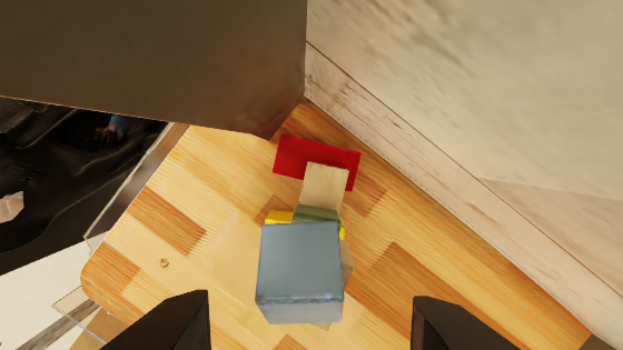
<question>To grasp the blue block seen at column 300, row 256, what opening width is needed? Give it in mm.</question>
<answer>About 29 millimetres.</answer>
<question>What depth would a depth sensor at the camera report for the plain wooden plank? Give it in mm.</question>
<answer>About 192 millimetres.</answer>
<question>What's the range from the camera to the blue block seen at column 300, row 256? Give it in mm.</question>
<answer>About 101 millimetres.</answer>
